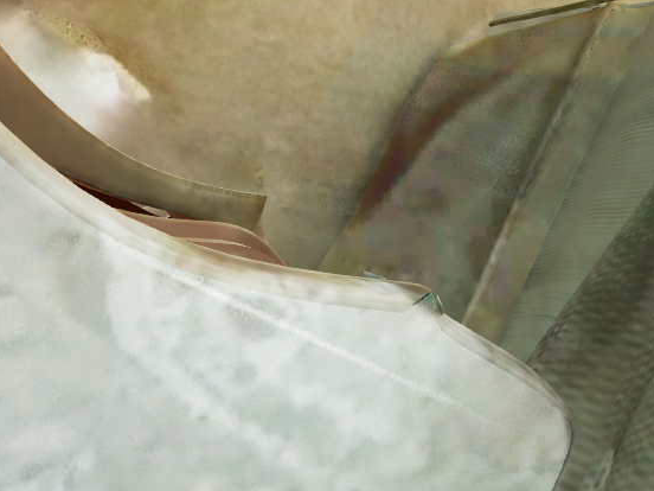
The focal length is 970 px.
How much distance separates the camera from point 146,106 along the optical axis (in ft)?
2.361

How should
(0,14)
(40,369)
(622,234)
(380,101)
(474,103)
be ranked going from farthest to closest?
(380,101) → (474,103) → (0,14) → (622,234) → (40,369)

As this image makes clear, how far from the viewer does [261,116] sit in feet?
2.466

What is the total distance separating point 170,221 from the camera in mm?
288

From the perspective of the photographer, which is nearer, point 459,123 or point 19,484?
point 19,484

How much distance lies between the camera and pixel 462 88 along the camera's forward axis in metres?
0.744

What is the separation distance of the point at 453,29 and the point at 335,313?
650 mm

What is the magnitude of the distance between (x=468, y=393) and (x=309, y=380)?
36mm

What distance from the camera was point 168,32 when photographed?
0.721m

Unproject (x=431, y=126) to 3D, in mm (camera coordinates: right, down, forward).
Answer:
(81, -92, 753)

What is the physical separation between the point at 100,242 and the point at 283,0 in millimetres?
607

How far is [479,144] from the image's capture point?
0.700 metres

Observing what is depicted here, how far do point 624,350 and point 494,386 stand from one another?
0.131 feet

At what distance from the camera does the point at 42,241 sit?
16.9 centimetres

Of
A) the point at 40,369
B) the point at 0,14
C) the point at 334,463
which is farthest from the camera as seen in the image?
the point at 0,14

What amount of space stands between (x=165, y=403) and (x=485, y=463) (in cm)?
7.0

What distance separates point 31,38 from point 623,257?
54.8cm

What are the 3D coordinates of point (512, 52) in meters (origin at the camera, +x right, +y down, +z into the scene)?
(0.137, -0.142, 0.719)

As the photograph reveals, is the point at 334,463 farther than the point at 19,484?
Yes

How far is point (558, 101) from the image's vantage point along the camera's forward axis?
65.7 cm

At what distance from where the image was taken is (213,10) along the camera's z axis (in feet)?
2.398

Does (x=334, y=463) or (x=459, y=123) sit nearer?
(x=334, y=463)

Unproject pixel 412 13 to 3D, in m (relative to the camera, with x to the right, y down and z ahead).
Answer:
(0.070, -0.188, 0.789)
